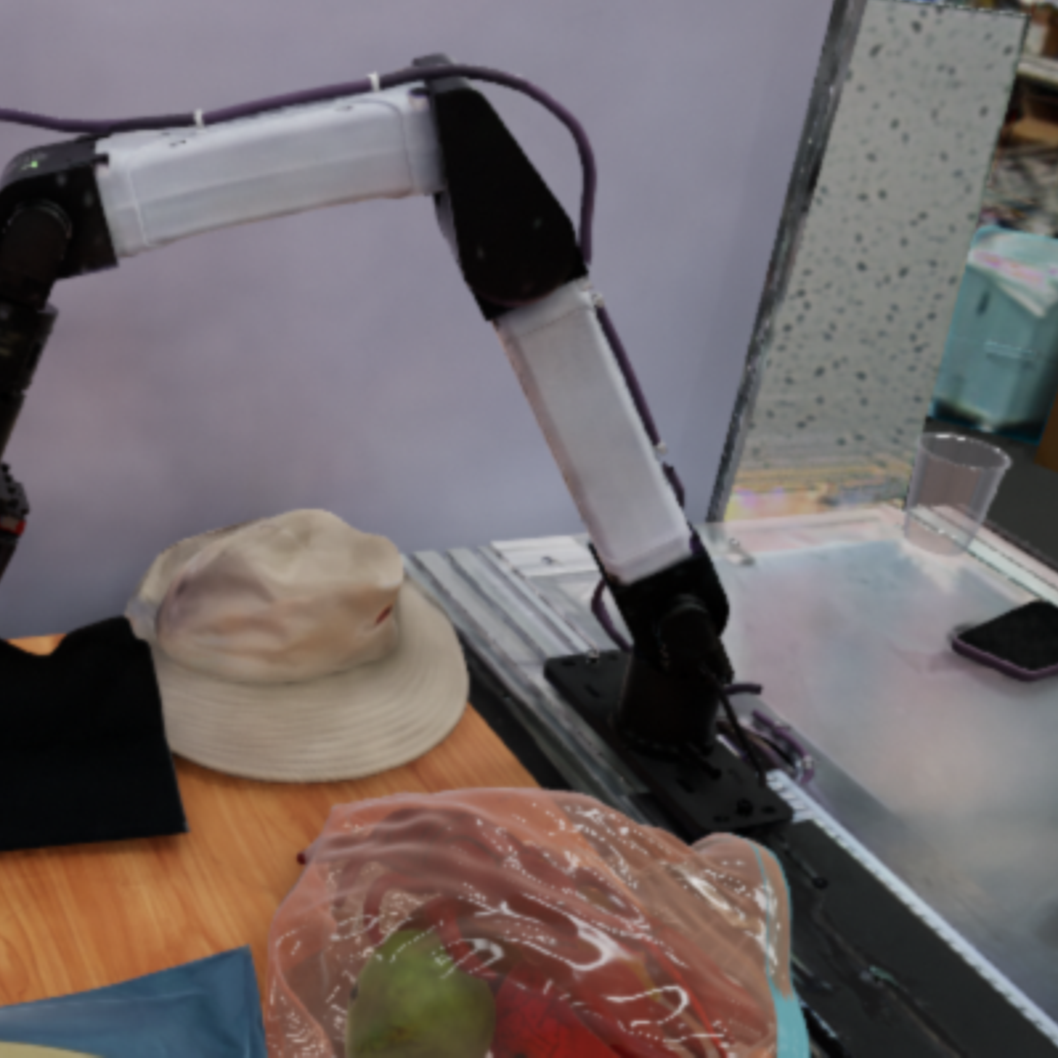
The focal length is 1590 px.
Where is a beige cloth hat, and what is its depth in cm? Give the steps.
Location: (311, 635)
Opposite edges: (256, 520), (343, 781)
Size in pixels = sqrt((343 - 256)^2 + (781 - 520)^2) = 275 px
Actual size: about 18.5 cm
Depth = focal length * actual size / size in pixels = 1590 * 18.5 / 275 = 107.0 cm
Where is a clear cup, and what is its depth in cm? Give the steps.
Location: (947, 523)
Opposite edges: (917, 548), (969, 437)
Size in pixels = sqrt((969 - 917)^2 + (548 - 437)^2) = 123 px
Actual size: about 11.3 cm
Depth = focal length * actual size / size in pixels = 1590 * 11.3 / 123 = 146.1 cm
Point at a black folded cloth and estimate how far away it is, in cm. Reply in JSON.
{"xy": [51, 762], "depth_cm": 94.4}
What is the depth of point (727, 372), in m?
1.347
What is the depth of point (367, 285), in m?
1.176
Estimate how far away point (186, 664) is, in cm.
104.3
